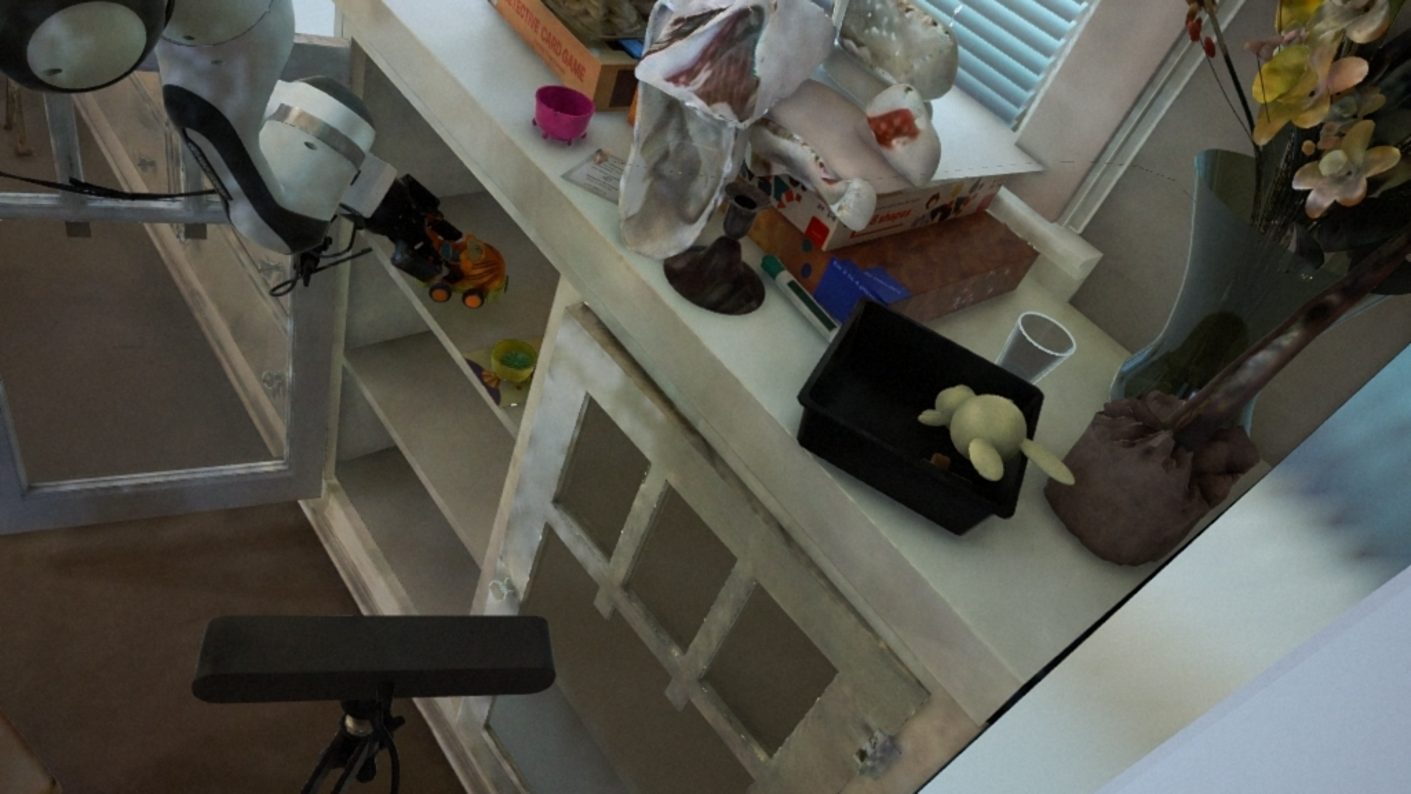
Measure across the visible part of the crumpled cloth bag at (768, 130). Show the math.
True span: about 26.0 cm
Edge pixels: (633, 130), (935, 130)
Span in the image = 935 - 633 = 302 px
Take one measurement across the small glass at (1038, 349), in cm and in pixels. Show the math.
True span: about 5.0 cm
Edge pixels: (1010, 334), (1062, 362)
Span in the image = sqrt((1062 - 1010)^2 + (362 - 334)^2) = 59 px
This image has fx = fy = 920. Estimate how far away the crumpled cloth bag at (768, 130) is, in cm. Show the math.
Distance = focal length * true span / span in the image = 920 * 26.0 / 302 = 79.2 cm
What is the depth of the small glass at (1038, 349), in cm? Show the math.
Distance = focal length * true span / span in the image = 920 * 5.0 / 59 = 78.0 cm
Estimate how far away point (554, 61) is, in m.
1.000
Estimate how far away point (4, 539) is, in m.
1.563
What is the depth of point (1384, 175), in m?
0.612
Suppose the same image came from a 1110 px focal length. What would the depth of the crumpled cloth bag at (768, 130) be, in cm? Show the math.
Distance = focal length * true span / span in the image = 1110 * 26.0 / 302 = 95.6 cm
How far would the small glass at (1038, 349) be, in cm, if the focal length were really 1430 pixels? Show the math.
Distance = focal length * true span / span in the image = 1430 * 5.0 / 59 = 121.2 cm
